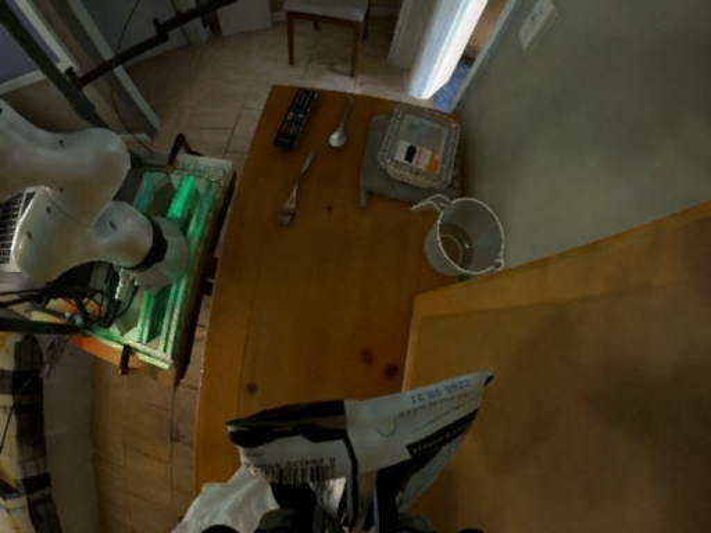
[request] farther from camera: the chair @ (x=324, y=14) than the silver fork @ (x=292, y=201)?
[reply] yes
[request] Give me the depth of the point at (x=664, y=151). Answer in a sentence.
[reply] Seen from the camera, the point at (x=664, y=151) lies at a depth of 17.6 centimetres.
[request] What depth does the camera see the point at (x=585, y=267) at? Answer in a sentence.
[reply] The depth of the point at (x=585, y=267) is 20.2 centimetres.
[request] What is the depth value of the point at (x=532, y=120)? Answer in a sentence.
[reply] The point at (x=532, y=120) has a depth from the camera of 42.0 centimetres.
